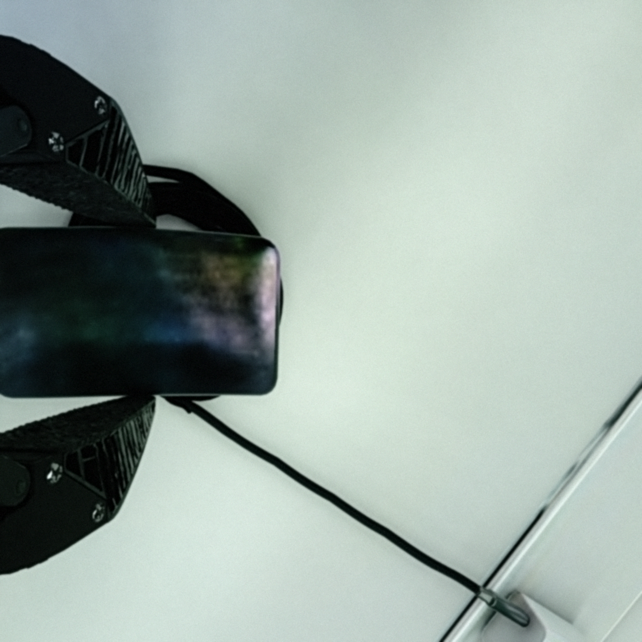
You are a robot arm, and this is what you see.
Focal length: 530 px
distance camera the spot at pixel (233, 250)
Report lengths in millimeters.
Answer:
187 mm
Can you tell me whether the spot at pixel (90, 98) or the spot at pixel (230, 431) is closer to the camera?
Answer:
the spot at pixel (90, 98)
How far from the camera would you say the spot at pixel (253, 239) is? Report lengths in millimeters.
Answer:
191 mm
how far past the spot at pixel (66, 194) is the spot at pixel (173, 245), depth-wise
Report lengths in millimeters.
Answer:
34 mm
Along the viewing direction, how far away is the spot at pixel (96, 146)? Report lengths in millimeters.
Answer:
142 mm
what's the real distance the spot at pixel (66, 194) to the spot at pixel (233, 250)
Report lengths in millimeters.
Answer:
57 mm
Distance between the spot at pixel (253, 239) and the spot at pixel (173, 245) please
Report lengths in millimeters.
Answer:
28 mm
